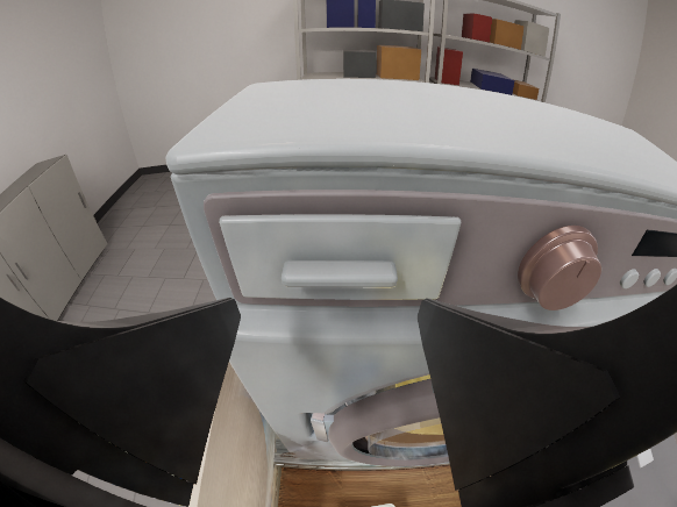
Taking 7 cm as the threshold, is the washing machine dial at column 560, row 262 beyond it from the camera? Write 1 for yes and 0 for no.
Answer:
1
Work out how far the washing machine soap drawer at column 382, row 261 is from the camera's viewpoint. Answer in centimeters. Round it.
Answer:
It's 14 cm away.
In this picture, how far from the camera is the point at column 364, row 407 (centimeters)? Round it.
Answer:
It's 21 cm away.
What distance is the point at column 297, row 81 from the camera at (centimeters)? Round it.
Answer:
Approximately 20 cm.
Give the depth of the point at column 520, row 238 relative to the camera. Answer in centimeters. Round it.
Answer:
Depth: 13 cm.
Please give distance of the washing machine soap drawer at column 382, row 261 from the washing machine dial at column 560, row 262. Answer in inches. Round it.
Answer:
About 3 in apart.
